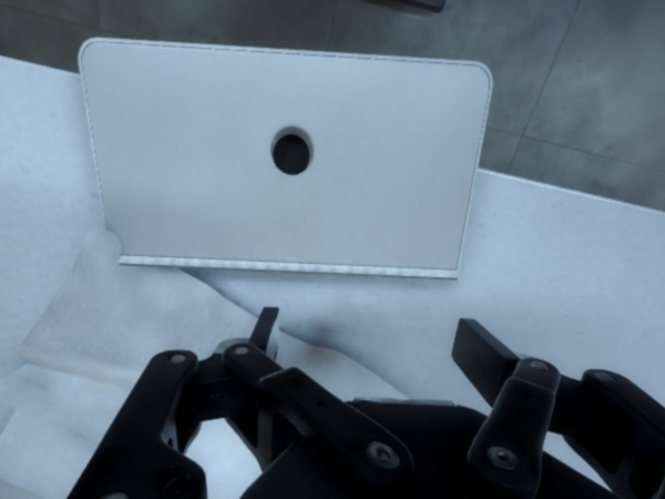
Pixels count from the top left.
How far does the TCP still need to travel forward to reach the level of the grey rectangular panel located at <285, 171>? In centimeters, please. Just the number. 2.1
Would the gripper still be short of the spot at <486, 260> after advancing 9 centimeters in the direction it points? no
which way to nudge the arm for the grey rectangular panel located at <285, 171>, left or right left
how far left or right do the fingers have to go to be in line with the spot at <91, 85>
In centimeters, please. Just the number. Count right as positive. -11.9
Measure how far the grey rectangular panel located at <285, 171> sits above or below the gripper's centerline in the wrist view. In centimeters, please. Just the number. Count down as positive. -7.1
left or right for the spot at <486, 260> right
